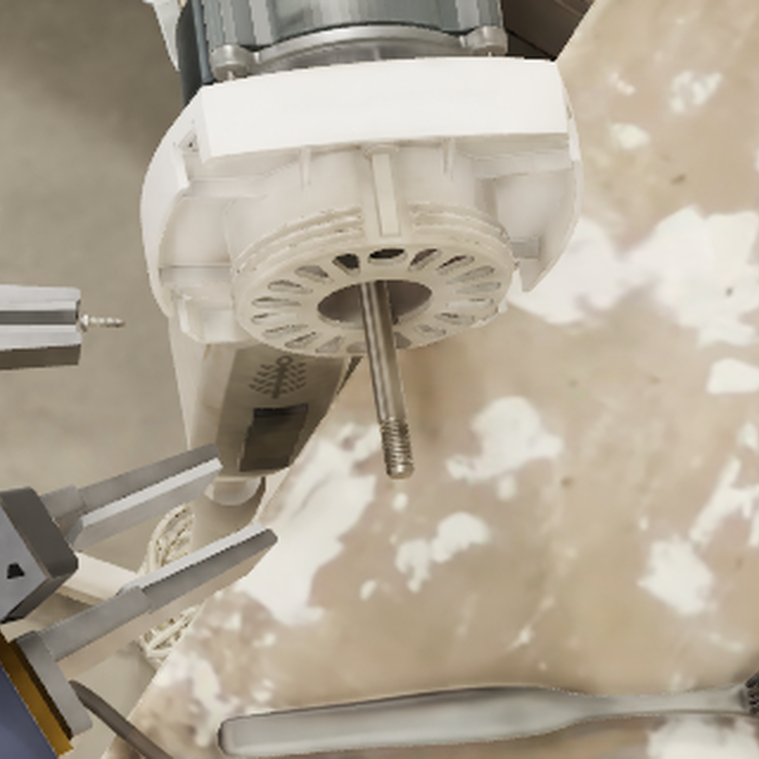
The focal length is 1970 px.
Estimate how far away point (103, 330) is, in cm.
157.2
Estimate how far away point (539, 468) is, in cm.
66.8
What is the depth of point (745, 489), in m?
0.666
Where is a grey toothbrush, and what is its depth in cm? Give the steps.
Position in the image: (504, 703)
Edge pixels: (487, 685), (491, 739)
Apparent size = √((491 - 487)² + (739 - 685)²) = 54 px
Physical size ≈ 1.7 cm
Depth = focal length · physical size / apparent size = 1970 · 1.7 / 54 = 62.0 cm
